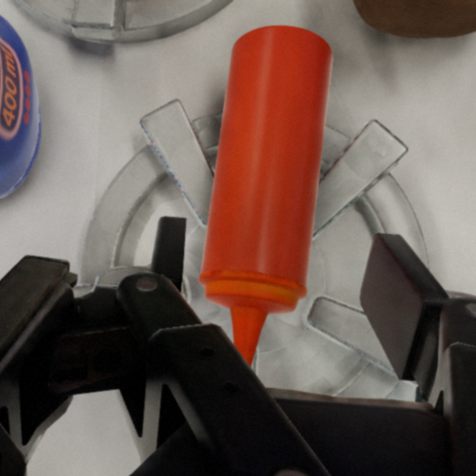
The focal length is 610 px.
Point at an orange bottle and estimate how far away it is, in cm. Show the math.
Pixel: (254, 232)
Endpoints: (212, 190), (316, 201)
Size in pixels = √((316 − 212)² + (201 − 190)²) = 105 px
True size ≈ 3.3 cm
Depth = focal length × true size ÷ size in pixels = 610 × 3.3 ÷ 105 = 19.2 cm
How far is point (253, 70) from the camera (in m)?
0.200
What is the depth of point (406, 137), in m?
0.237
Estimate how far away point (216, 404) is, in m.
0.083
